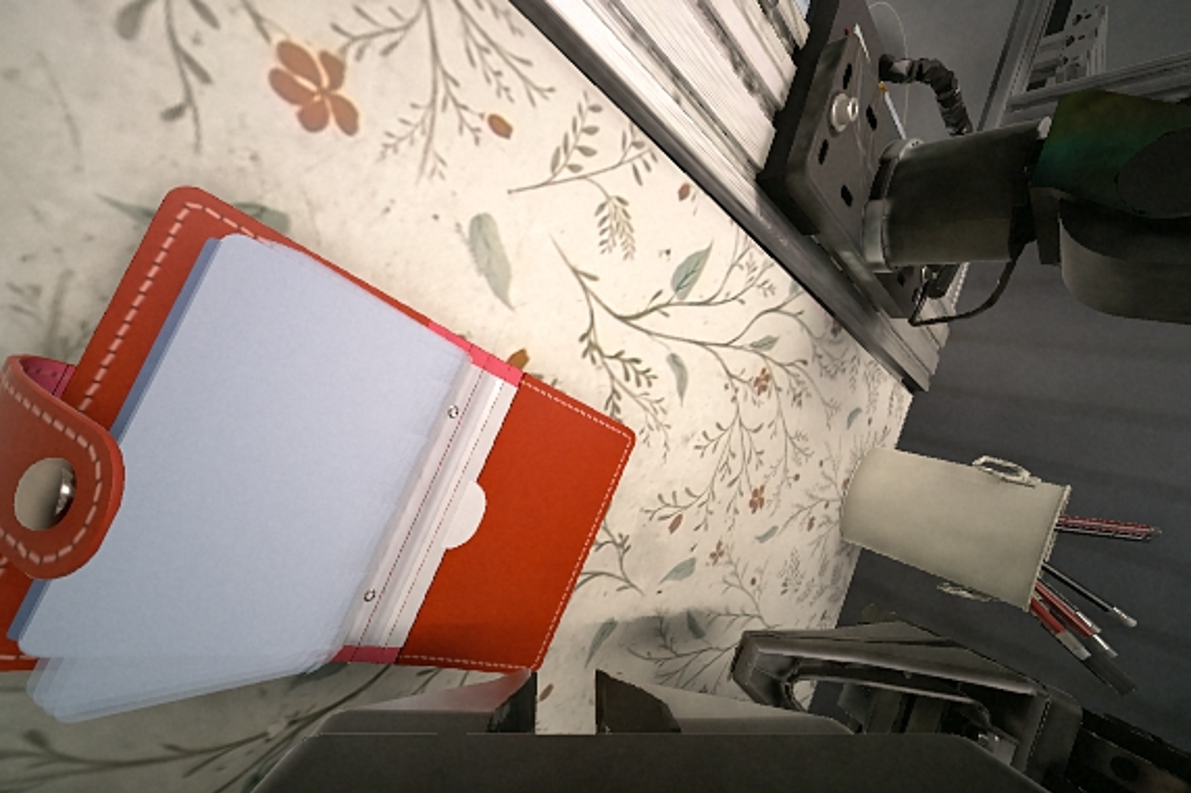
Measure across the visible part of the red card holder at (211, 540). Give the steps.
Actual size ≈ 9.8 cm
Edge pixels: (173, 701), (388, 295)
Apparent size = sqrt((388 - 173)^2 + (701 - 295)^2) = 459 px
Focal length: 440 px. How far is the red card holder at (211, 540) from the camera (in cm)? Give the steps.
Depth = focal length * actual size / apparent size = 440 * 9.8 / 459 = 9.4 cm
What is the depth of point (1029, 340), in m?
0.428
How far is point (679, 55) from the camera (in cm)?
17.0
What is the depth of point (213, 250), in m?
0.093
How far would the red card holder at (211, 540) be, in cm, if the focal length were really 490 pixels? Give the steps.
Depth = focal length * actual size / apparent size = 490 * 9.8 / 459 = 10.5 cm
